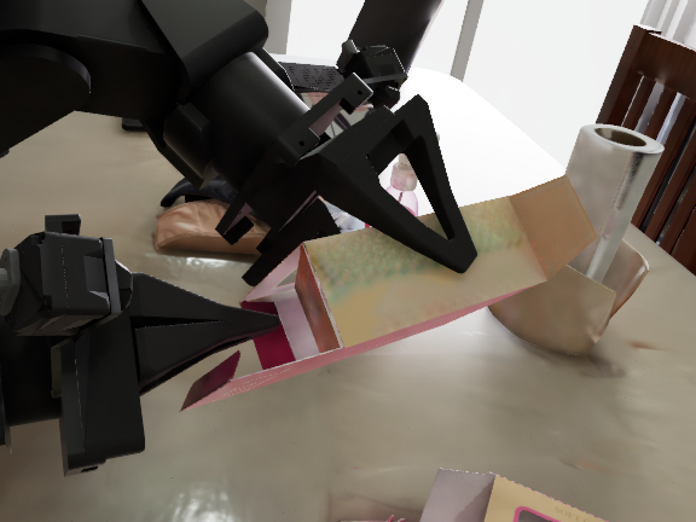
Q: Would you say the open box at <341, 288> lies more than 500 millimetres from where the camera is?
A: no
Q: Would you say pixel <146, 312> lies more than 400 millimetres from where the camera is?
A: no
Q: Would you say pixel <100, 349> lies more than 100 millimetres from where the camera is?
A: yes
